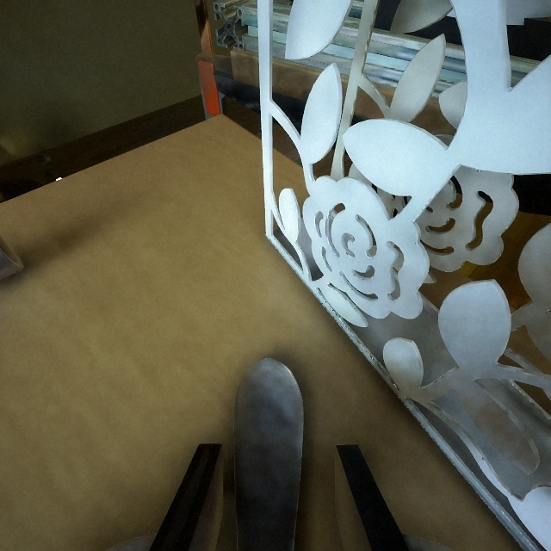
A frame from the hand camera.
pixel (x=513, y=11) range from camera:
20 cm
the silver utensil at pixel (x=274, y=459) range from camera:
8 cm
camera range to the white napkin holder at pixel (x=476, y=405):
7 cm
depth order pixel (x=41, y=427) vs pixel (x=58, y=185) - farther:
Pixel (x=58, y=185)
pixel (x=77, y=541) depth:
8 cm
